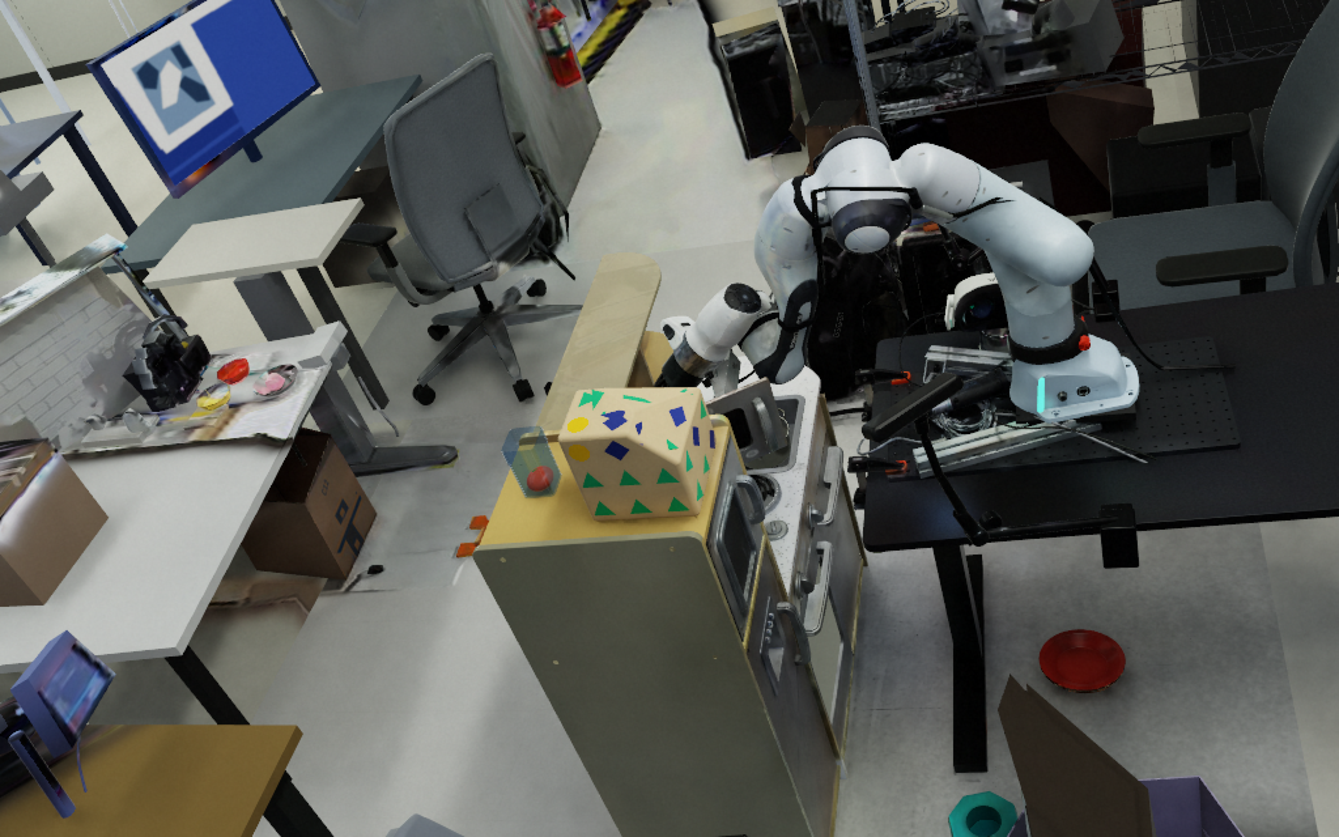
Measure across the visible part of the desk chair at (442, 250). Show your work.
Real span: about 60.5 cm
Opposite edges: (371, 277), (545, 211)
Span in pixels = sqrt((545 - 371)^2 + (277 - 211)^2) = 186 px
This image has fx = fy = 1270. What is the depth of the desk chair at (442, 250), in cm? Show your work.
Distance = focal length * real span / span in pixels = 1270 * 60.5 / 186 = 413.1 cm
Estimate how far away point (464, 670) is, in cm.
327.5
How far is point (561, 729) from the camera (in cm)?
303.4
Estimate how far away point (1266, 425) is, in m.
2.181
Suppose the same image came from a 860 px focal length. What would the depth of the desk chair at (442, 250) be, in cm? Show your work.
Distance = focal length * real span / span in pixels = 860 * 60.5 / 186 = 279.7 cm
